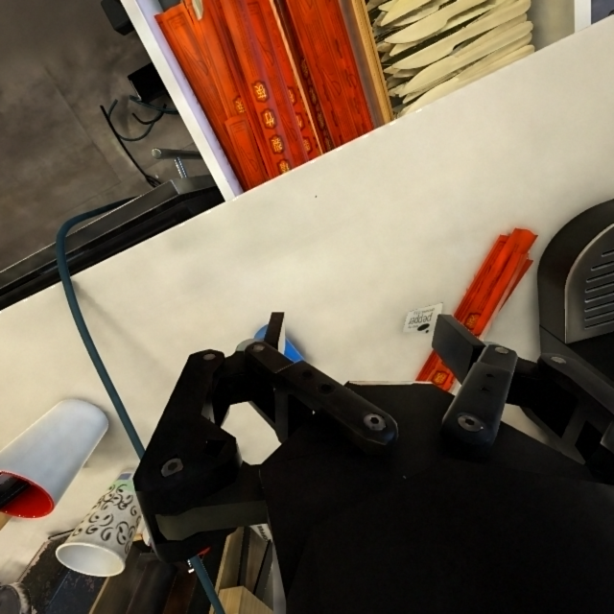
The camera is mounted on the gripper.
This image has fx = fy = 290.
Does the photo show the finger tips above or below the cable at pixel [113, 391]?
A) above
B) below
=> A)
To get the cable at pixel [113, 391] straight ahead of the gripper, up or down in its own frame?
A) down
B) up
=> A)
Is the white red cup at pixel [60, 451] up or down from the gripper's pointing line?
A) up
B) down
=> B)
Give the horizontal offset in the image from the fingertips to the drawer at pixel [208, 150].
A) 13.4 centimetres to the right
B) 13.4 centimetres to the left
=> B)
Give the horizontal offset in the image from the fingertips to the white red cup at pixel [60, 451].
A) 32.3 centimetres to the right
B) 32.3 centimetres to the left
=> B)
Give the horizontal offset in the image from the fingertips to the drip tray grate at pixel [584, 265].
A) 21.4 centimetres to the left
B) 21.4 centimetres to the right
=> B)
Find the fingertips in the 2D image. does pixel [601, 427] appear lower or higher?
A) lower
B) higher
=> A)
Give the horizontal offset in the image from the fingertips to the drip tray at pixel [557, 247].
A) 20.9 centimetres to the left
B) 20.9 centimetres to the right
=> B)
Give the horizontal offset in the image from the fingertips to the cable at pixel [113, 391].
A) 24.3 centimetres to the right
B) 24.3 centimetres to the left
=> B)
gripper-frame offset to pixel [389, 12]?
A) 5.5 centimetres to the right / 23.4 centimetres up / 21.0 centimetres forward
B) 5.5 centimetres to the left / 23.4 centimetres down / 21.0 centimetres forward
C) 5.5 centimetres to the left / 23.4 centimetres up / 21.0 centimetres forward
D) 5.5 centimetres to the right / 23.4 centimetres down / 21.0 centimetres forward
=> A)
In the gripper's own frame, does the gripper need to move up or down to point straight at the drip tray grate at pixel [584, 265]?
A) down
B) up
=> B)
